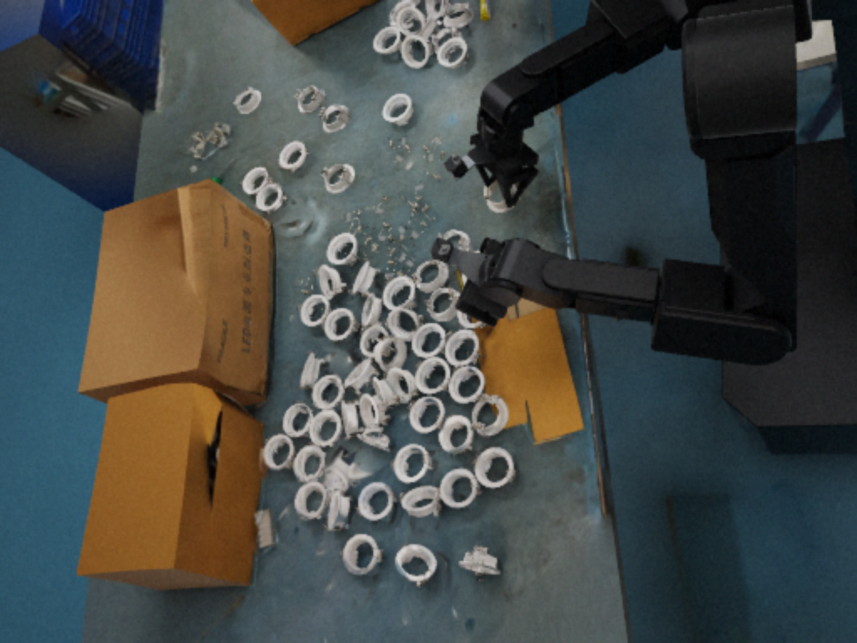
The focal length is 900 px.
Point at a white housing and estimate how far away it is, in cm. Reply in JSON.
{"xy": [270, 442], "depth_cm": 153.6}
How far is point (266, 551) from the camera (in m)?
1.49
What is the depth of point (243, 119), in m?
1.93
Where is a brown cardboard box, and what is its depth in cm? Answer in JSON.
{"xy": [183, 245], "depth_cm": 157.6}
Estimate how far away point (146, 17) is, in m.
2.27
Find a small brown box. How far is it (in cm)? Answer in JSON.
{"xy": [166, 481], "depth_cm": 139.1}
